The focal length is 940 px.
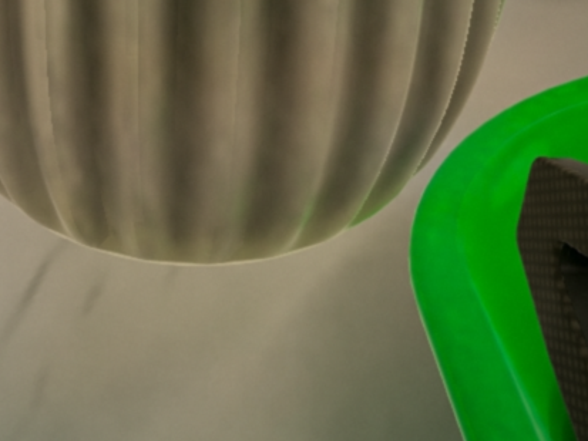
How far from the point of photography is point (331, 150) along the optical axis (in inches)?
4.84

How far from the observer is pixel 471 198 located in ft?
0.870

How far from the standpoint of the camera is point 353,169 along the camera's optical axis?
5.04 inches

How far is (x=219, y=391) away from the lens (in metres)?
0.364

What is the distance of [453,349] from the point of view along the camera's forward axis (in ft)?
0.749

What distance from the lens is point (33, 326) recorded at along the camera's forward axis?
41.4cm

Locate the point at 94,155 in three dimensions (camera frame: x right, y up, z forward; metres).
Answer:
(-0.026, 0.008, 0.119)

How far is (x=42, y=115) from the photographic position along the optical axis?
0.113 m

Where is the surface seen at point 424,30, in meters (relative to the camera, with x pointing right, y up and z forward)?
(0.016, 0.024, 0.120)

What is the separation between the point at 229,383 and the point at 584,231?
26.5 centimetres

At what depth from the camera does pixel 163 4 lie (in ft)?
0.337

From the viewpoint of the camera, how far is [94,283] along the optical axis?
424 millimetres

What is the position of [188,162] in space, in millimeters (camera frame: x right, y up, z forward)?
(-13, 7, 118)

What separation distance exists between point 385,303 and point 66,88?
0.275 m
